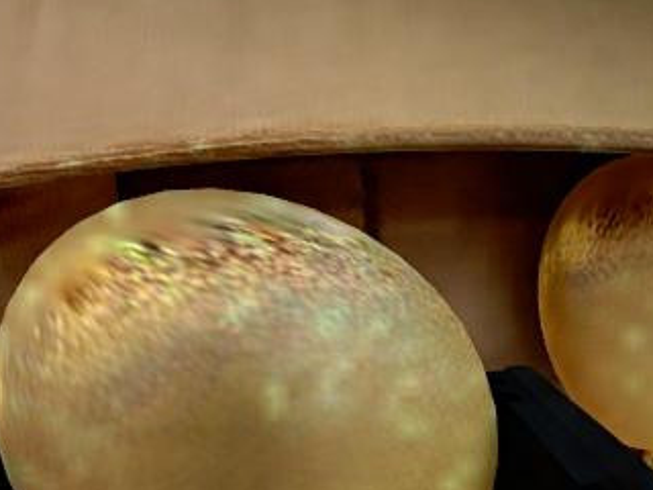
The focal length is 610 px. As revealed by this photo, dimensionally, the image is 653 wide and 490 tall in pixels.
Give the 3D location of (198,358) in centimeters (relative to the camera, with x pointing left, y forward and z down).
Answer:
(1.0, 4.4, 0.8)

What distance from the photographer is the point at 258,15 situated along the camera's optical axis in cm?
6.2

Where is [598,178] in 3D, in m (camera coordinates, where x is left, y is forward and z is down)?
(-0.049, 0.102, -0.013)

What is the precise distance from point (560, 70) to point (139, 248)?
1.81 inches

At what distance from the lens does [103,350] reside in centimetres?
4.4

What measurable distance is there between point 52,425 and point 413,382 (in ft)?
0.100

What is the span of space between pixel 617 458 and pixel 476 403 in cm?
1.5

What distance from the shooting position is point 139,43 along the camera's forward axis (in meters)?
0.062

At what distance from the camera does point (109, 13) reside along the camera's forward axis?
0.208ft

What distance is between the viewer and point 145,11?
0.207 ft

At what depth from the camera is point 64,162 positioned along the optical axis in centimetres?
6.0

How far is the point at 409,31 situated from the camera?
6.1 cm

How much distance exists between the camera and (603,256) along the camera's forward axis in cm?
9.5

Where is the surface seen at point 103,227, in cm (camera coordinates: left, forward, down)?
(2.0, 5.1, -0.2)

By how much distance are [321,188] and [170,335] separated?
8.5cm

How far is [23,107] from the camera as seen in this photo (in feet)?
0.201

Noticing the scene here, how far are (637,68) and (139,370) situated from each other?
0.059 m
